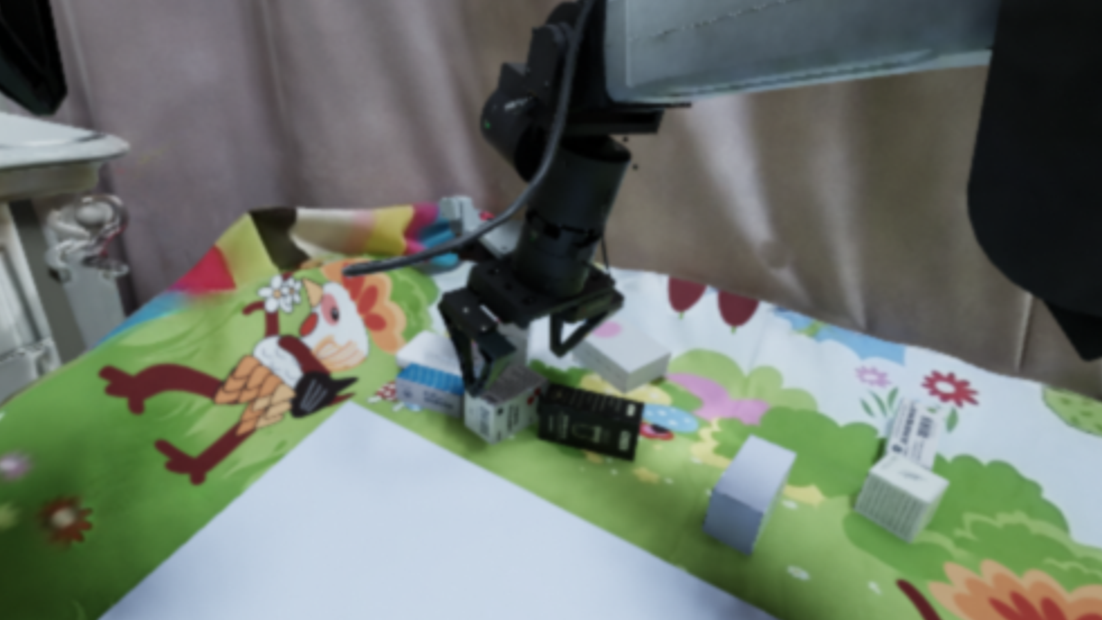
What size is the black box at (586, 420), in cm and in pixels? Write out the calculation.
True size ≈ 8.2 cm
Edge pixels: (540, 411), (639, 432)
Apparent size = sqrt((639 - 540)^2 + (432 - 411)^2) = 101 px
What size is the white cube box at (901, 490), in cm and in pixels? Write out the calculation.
True size ≈ 5.3 cm
Edge pixels: (883, 527), (915, 464)
Apparent size = sqrt((915 - 883)^2 + (527 - 464)^2) = 71 px
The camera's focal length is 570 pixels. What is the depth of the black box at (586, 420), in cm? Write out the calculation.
Depth = focal length * true size / apparent size = 570 * 8.2 / 101 = 46.3 cm
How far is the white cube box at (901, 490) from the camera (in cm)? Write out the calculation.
Depth = focal length * true size / apparent size = 570 * 5.3 / 71 = 42.5 cm
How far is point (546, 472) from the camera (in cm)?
45.6
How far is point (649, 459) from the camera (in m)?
0.479
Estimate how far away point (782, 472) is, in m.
0.411
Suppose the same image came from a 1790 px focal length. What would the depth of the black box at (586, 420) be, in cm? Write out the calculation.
Depth = focal length * true size / apparent size = 1790 * 8.2 / 101 = 145.3 cm
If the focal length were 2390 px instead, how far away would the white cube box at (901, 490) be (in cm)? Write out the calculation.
Depth = focal length * true size / apparent size = 2390 * 5.3 / 71 = 178.4 cm
